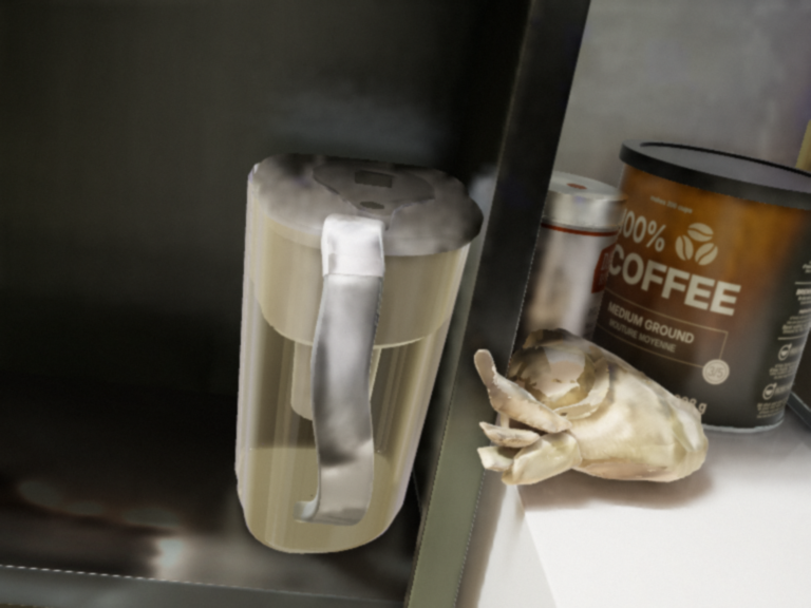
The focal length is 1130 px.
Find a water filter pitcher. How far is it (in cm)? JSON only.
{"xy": [344, 347], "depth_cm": 60.9}
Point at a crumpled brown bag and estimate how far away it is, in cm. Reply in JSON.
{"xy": [590, 422], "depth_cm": 62.6}
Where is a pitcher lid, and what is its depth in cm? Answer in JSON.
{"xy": [422, 222], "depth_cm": 67.3}
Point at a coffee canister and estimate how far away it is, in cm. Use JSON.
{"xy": [636, 152], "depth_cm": 77.7}
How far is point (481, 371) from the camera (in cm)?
61.1
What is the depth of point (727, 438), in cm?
77.1
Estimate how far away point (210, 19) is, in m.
0.864
